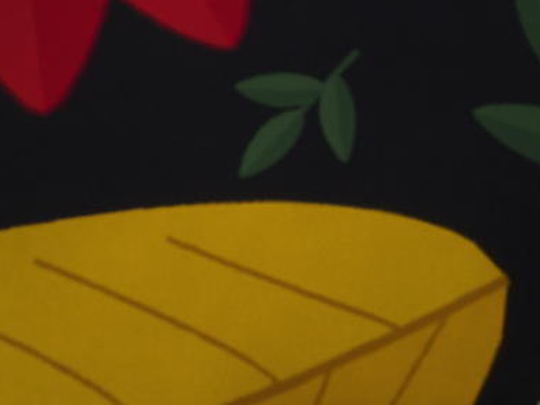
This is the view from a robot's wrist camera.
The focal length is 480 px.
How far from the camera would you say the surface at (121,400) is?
about 3.8 in
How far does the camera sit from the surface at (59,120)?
about 4.1 in
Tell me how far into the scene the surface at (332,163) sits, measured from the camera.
about 4.0 in
